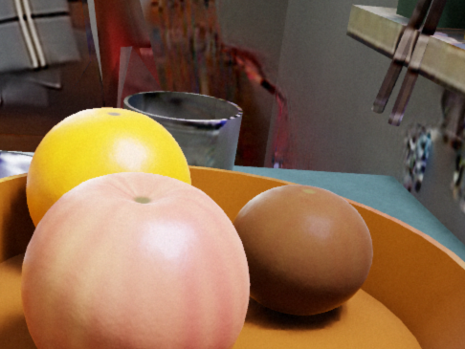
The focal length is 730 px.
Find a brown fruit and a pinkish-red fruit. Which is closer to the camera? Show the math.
Brown fruit: pixel (333, 249), depth ≈ 29.8 cm
Pinkish-red fruit: pixel (169, 256), depth ≈ 22.4 cm
Compare the depths: 22.4 < 29.8
Closer to the camera: pinkish-red fruit
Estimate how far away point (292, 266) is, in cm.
29.8
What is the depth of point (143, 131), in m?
0.321
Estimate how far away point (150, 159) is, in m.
0.315
